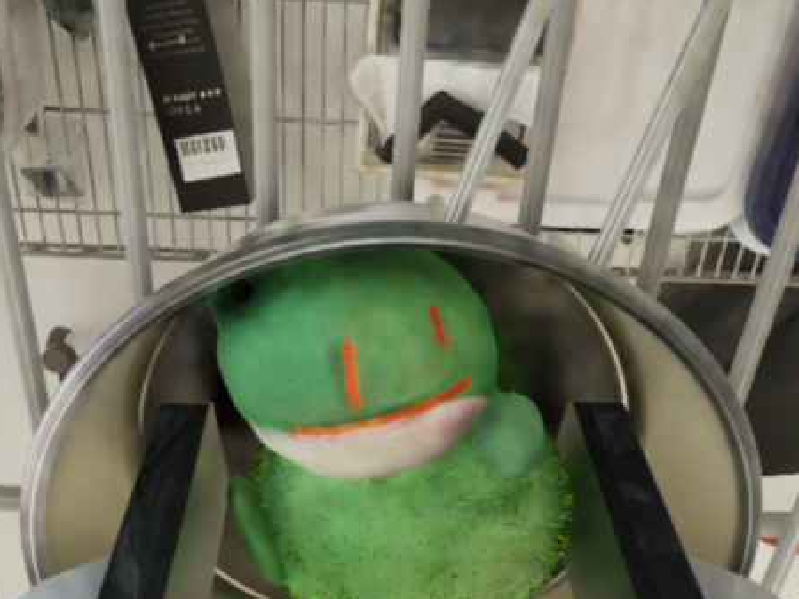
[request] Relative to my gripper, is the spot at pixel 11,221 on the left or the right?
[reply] Left.
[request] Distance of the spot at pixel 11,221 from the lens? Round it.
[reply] Approximately 4 in.
